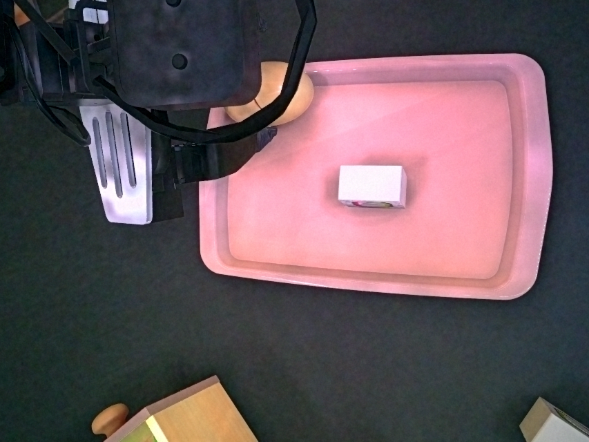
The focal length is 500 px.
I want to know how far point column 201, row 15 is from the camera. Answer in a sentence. Along the camera's viewing axis, point column 201, row 15 is 16.2 centimetres out.
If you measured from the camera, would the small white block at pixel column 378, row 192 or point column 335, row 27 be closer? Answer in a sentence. In the comparison between the small white block at pixel column 378, row 192 and point column 335, row 27, the closer to the camera is the small white block at pixel column 378, row 192.
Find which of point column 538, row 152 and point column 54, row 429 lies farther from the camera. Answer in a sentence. From the camera's viewpoint, the farther of point column 538, row 152 and point column 54, row 429 is point column 54, row 429.
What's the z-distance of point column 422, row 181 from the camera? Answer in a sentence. From the lens, point column 422, row 181 is about 32.6 centimetres away.
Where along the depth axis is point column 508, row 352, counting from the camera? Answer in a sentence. Point column 508, row 352 is at a depth of 30.5 centimetres.
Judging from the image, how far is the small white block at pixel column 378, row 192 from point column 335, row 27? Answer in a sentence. A string stretched from the small white block at pixel column 378, row 192 to point column 335, row 27 would measure 13.7 centimetres.
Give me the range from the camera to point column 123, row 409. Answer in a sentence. The range from the camera to point column 123, row 409 is 31.1 centimetres.
